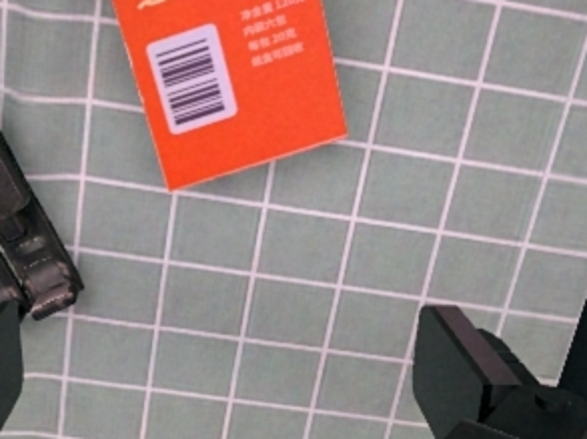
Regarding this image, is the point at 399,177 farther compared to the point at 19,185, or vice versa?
the point at 399,177

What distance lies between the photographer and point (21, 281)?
35.3 centimetres

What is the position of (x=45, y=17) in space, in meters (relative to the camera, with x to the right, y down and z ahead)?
(-0.117, -0.095, 0.323)

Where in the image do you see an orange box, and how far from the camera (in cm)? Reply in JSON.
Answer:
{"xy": [245, 41], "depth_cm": 28.9}

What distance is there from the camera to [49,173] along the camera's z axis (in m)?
0.342

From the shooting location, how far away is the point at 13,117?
0.333m

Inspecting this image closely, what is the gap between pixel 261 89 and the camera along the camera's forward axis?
0.967 feet

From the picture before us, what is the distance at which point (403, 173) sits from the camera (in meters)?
0.361

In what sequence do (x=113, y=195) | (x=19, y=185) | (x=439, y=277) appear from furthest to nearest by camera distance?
(x=439, y=277) > (x=113, y=195) > (x=19, y=185)

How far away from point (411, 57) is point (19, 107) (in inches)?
7.62

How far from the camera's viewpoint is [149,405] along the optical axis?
0.382 meters

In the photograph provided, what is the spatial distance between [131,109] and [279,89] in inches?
3.37

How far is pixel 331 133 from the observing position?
30.3cm

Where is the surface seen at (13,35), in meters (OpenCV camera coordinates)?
(-0.133, -0.087, 0.324)

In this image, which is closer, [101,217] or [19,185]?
[19,185]

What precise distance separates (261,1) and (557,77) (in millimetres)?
161

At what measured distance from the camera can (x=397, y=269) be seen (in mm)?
375

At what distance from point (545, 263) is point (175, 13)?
0.235m
